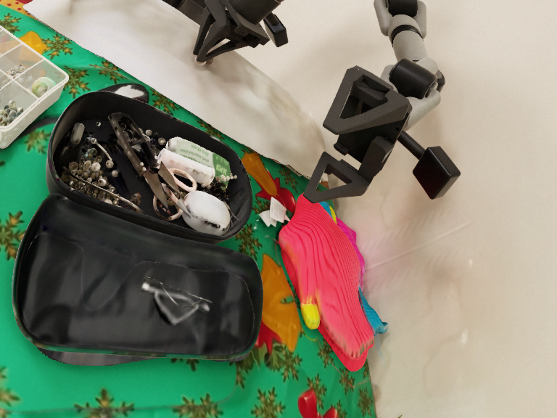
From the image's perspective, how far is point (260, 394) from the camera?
8.88 inches

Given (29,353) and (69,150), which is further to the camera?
(69,150)

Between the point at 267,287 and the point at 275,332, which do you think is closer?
the point at 275,332

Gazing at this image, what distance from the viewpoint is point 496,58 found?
0.395 meters

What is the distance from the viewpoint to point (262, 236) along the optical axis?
33.9cm

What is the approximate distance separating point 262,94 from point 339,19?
0.624m

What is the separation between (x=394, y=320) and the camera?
0.409m

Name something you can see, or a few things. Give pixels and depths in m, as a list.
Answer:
- pink-handled small scissors (181, 184): 0.243 m
- black thread snips (167, 175): 0.234 m

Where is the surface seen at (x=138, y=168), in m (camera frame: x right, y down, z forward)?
(-0.116, -0.033, 0.212)

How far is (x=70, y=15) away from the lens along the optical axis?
0.230 m

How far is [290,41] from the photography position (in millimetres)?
1022

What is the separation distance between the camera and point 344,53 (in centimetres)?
74.3

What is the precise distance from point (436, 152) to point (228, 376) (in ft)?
0.957

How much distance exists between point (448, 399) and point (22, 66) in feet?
2.154

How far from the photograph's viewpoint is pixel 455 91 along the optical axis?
0.454m

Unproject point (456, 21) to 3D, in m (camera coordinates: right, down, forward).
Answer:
(0.438, -0.461, 0.485)

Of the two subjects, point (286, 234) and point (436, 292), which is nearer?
point (286, 234)

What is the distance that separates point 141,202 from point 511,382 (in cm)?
50.4
